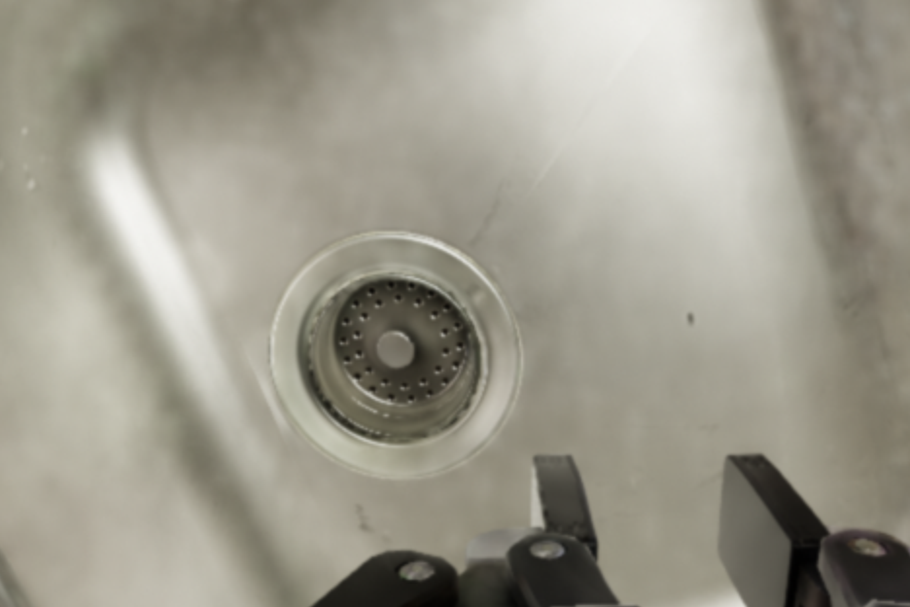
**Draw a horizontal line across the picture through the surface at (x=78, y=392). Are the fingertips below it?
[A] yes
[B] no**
[A] yes

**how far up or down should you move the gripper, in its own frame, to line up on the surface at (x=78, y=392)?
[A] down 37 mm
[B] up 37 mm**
[A] down 37 mm

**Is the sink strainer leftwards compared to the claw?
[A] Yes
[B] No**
[A] Yes

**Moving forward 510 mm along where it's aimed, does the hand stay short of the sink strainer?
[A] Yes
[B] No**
[B] No

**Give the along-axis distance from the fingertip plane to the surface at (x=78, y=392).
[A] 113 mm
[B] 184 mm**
[B] 184 mm

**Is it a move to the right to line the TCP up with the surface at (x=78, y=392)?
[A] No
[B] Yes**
[A] No

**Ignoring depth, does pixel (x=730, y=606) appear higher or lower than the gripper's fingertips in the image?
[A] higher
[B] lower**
[B] lower

